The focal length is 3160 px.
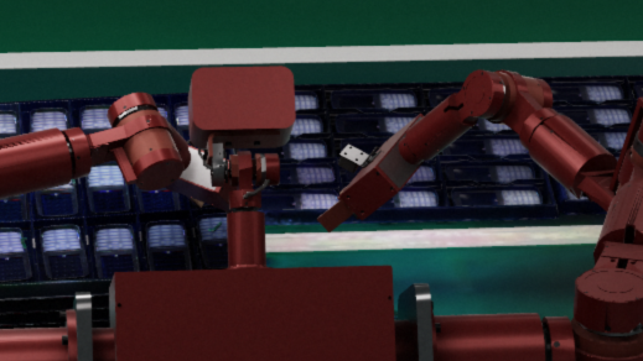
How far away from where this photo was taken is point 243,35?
4660 mm

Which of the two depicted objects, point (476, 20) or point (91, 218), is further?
point (476, 20)

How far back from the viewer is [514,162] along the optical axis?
4364 mm

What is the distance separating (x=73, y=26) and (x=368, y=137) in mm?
530

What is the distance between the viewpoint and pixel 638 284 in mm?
3306

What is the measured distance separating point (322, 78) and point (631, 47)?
0.469 m

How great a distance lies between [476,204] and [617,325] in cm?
101.4

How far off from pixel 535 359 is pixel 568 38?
1463 millimetres

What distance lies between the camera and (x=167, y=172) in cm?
361.2

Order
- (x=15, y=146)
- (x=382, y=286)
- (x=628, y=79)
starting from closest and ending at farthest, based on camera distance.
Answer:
(x=382, y=286), (x=15, y=146), (x=628, y=79)

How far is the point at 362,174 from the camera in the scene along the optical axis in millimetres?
3878

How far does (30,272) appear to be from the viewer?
12.564 ft

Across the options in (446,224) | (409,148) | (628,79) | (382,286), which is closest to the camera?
(382,286)

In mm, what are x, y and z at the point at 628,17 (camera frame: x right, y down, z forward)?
(461, -244, 4746)

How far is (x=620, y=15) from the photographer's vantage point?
4752mm

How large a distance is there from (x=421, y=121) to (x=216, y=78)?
23.11 inches

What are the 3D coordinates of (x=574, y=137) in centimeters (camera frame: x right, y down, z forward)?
(29.6, -5.0, 370.6)

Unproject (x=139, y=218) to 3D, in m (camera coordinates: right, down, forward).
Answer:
(-0.226, 0.047, 3.933)

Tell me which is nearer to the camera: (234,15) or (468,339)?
(468,339)

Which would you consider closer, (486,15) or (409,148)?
(409,148)

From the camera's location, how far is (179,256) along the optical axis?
3.873 m

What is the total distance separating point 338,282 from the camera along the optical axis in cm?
323.8

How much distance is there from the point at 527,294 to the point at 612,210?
25.79 inches
